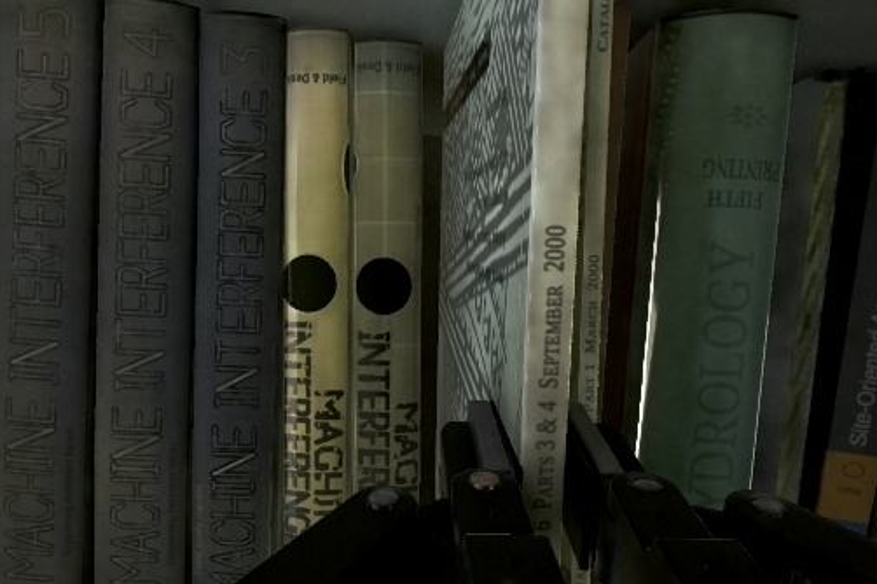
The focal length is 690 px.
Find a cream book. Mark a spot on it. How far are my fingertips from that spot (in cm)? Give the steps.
Where the fingertips would meet: at (520, 436), depth: about 16.7 cm
Cream book: at (393, 438), depth: about 29.0 cm
Ahead = object depth - fingertip depth = 29.0 - 16.7 = 12.3 cm
Right of the fingertips: about -3.0 cm
Down from the fingertips: about 1.6 cm
Straight-line distance = sqrt(ahead^2 + right^2 + down^2) = sqrt(12.3^2 + (-3.0)^2 + 1.6^2) = 12.8 cm
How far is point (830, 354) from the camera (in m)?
0.252
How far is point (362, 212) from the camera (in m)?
0.281
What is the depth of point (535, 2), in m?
0.119
